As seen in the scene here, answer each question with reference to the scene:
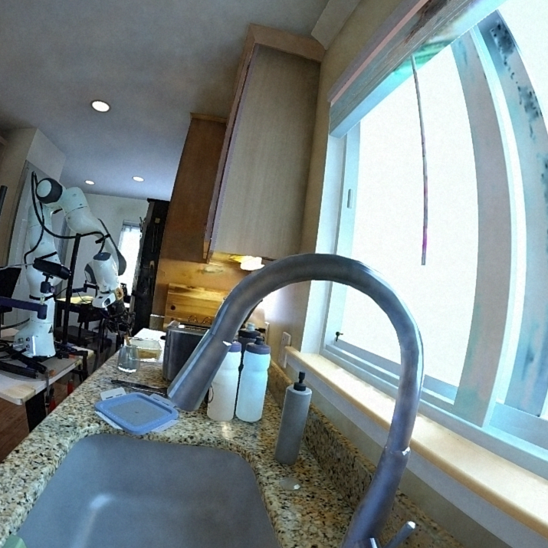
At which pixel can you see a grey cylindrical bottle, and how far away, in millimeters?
(296, 418), 507 millimeters

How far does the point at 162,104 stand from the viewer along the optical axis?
161.9 centimetres

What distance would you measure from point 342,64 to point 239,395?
3.636ft

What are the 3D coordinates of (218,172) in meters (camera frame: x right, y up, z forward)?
(-0.193, 0.355, 0.925)

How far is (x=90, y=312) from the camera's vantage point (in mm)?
2500

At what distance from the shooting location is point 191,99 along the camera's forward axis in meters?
1.563

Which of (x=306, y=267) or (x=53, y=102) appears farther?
(x=53, y=102)

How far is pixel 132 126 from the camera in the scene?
1917 mm

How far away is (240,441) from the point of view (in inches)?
22.81

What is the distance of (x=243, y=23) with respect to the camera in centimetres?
91.7

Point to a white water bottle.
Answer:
(254,352)

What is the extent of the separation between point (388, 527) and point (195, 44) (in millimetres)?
1813

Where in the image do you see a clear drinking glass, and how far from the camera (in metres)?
[130,364], 0.852 metres

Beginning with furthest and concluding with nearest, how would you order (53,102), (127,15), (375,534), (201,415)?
1. (53,102)
2. (127,15)
3. (201,415)
4. (375,534)

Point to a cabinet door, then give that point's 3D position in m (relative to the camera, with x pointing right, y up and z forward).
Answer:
(217, 178), at (-0.195, 0.332, 0.924)

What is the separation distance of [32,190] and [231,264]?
4.051ft

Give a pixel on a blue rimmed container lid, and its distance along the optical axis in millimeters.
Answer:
(117, 415), 551 millimeters

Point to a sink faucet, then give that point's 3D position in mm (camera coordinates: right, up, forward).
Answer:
(365,536), at (109, -302, 214)

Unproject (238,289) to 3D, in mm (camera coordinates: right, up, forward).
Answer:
(-31, -13, 244)

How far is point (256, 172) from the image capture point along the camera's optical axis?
3.082ft

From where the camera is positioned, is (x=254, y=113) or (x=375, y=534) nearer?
(x=375, y=534)

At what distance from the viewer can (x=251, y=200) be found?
933 mm

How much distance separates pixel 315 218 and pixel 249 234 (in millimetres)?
225
